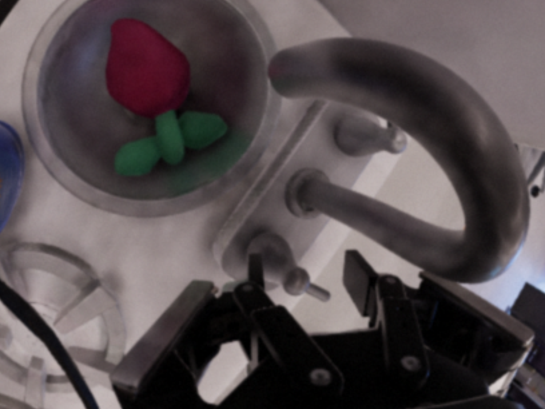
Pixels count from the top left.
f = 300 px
> Which horizontal and vertical shift centers the end effector on the toy tap knob near (368, 141)? Use centimetres. Just the number. Count left and up as positive.
-4.1, +7.1
> Which horizontal and vertical shift centers the end effector on the pink radish plushie near (151, 58)? Use centimetres. Just the number. Use signs: + is left and up.
+9.0, +12.2
> Which horizontal and vertical shift centers the end effector on the spot at (122, 213)? Use centimetres. Just the number. Use signs: + is left and up.
+10.9, +2.6
> Which horizontal and vertical shift centers the end effector on the spot at (84, 54)? Use centimetres. Just the number. Count left and up as positive.
+14.4, +13.7
> Which horizontal and vertical shift centers the end effector on the spot at (265, 132)? Use centimetres. Just the number. Use signs: + is left and up.
+2.0, +7.2
